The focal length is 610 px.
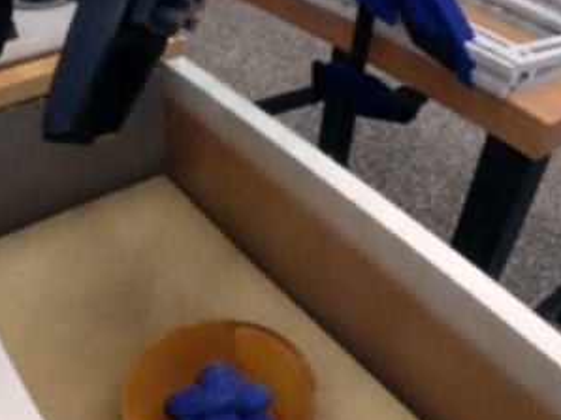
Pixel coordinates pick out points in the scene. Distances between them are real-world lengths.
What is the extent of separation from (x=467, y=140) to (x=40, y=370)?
1261 mm

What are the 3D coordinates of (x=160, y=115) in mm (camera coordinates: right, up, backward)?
(-71, 56, -357)

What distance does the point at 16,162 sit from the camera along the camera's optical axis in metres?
0.308

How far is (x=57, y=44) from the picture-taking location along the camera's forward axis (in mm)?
309

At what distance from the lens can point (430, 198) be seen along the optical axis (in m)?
1.169

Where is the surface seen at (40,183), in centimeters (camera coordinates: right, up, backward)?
(-13.4, 1.6, -32.6)

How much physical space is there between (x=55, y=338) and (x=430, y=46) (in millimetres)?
256

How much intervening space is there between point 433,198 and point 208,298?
927 millimetres

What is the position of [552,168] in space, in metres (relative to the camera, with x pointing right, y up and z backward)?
(0.627, 0.104, -1.325)

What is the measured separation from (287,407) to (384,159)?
1.056 m

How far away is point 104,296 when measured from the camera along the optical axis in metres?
0.302

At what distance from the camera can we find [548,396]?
196 mm

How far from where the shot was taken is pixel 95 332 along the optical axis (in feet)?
0.932

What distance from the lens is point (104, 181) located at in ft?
1.166

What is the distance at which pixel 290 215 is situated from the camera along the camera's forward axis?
288 millimetres

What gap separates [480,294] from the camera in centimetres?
21.2

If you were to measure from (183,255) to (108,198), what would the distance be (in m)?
0.067
